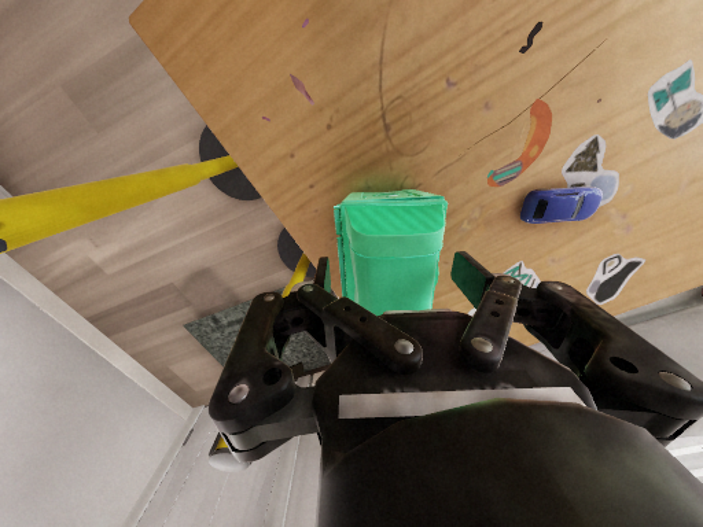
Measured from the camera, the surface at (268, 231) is 119.0 cm away.
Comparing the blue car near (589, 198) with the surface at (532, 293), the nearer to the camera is the surface at (532, 293).
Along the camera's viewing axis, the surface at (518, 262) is 25.7 cm out.
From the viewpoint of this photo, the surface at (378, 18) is 16.5 cm away.
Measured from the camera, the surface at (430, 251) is 14.3 cm away.
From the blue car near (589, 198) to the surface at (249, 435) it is 30.9 cm.
